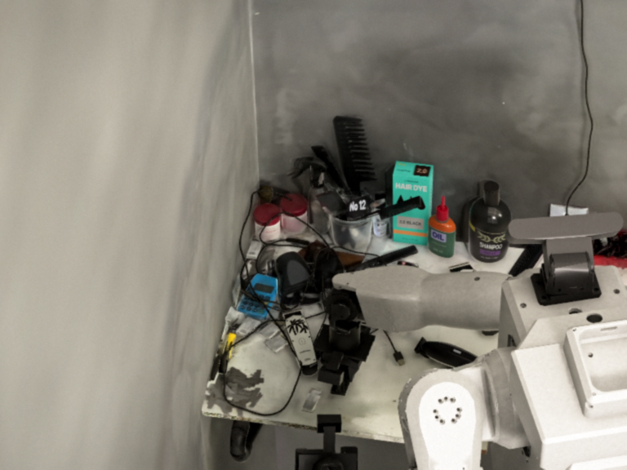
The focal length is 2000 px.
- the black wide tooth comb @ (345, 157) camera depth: 4.00 metres
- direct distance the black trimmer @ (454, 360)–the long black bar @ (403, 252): 0.33 metres
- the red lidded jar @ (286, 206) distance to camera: 4.09 metres
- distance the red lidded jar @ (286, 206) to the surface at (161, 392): 0.77 metres
